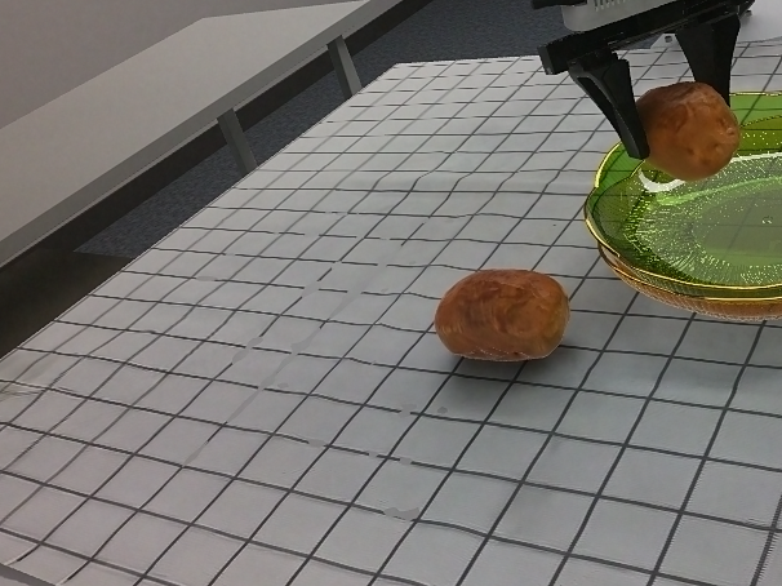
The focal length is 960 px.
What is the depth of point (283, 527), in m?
0.555
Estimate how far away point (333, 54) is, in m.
1.722
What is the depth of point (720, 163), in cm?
60.6
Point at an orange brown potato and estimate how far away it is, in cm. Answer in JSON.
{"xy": [679, 127], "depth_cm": 60.1}
